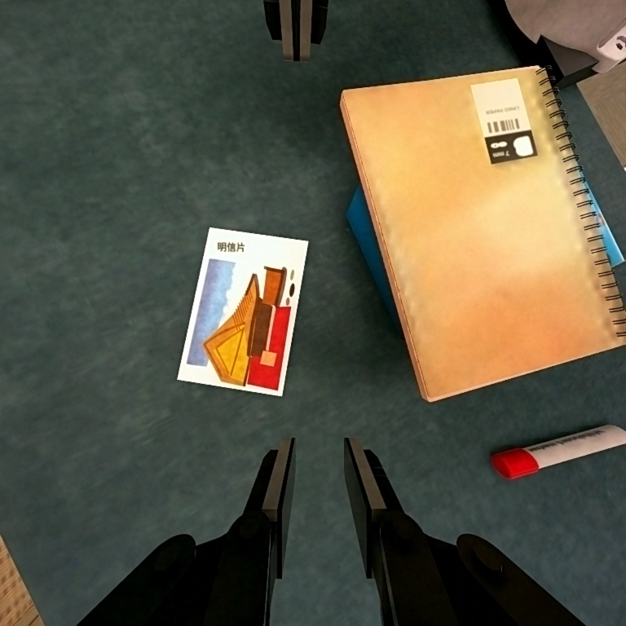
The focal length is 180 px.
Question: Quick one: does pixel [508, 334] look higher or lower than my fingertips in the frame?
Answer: higher

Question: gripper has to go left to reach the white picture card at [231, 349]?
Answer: yes

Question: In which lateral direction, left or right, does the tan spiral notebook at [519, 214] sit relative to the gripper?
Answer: right

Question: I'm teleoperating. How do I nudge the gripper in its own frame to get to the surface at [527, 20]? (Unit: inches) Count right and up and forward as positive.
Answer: +8.5, +14.7, +3.6

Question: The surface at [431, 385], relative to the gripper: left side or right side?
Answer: right

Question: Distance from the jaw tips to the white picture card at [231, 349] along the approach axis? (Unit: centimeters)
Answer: 7.7

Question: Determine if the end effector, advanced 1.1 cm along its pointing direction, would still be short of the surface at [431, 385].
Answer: yes

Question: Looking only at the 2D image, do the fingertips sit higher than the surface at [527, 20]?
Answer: no

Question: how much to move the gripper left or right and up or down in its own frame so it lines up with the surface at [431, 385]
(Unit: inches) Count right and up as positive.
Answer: +2.8, +1.1

